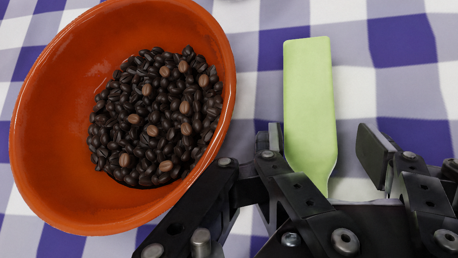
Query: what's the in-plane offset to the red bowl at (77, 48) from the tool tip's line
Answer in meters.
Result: 0.177 left, 0.044 up
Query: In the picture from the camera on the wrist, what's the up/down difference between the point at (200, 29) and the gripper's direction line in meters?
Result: 0.059 up
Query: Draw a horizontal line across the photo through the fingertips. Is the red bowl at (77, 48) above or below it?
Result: above
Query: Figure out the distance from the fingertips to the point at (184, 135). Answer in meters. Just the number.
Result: 0.093
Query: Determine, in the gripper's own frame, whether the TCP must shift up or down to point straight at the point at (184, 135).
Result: down
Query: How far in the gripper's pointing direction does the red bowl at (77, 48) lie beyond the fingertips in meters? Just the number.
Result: 0.066
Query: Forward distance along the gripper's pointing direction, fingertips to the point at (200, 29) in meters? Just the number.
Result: 0.050
